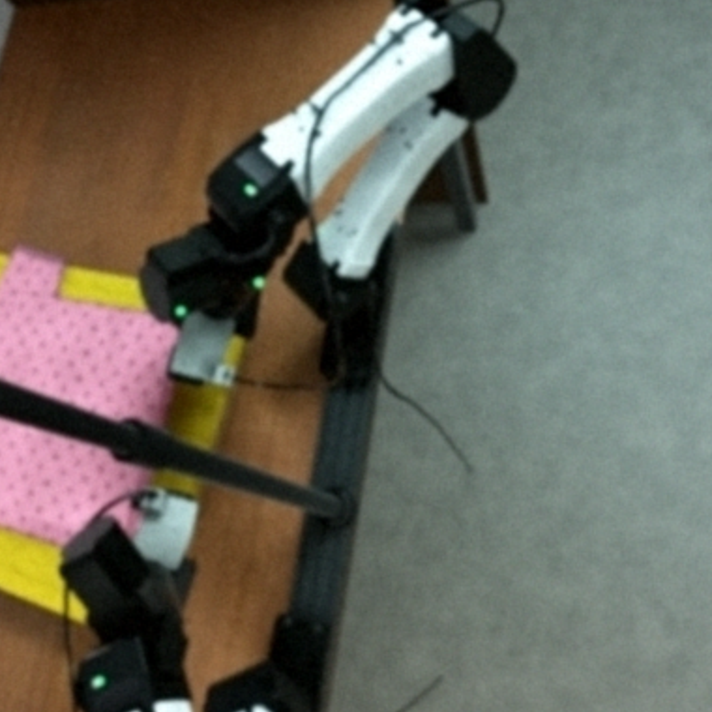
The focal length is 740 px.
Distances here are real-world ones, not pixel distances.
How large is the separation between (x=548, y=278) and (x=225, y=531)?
105.2 centimetres

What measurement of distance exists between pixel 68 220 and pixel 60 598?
1.986 feet

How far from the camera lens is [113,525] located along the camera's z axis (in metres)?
0.612

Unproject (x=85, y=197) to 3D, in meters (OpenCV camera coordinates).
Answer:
(-0.440, -0.255, 1.180)

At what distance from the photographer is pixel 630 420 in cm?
158.9

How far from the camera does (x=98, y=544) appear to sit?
0.595 m

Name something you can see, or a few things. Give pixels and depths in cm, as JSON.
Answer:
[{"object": "board", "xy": [23, 578], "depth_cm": 92.0}]

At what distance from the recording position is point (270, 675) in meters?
0.735

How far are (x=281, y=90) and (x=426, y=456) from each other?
2.836 ft

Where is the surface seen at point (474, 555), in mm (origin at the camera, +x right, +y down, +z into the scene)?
(250, 427, 1583)

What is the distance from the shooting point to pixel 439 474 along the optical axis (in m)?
1.652

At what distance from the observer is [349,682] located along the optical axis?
1.566 metres

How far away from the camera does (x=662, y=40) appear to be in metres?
1.821

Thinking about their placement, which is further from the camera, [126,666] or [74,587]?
[74,587]

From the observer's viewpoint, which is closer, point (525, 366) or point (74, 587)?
point (74, 587)

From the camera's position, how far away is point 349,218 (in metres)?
0.800

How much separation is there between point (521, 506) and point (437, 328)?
1.461ft

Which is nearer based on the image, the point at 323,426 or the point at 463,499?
the point at 323,426
